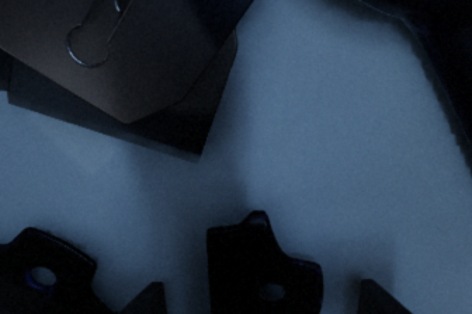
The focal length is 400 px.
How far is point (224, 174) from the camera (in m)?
0.100
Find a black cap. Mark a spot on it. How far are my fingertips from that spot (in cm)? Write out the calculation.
Where the fingertips would meet: at (262, 299), depth ~ 10.6 cm
Black cap: at (238, 261), depth ~ 10.4 cm
Ahead = object depth - fingertip depth = 10.4 - 10.6 = -0.2 cm
Right of the fingertips ~ -0.6 cm
Down from the fingertips ~ -1.1 cm
Distance = sqrt(ahead**2 + right**2 + down**2) = sqrt((-0.2)**2 + (-0.6)**2 + (-1.1)**2) = 1.3 cm
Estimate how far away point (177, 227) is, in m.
0.107
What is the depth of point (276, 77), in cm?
9.1
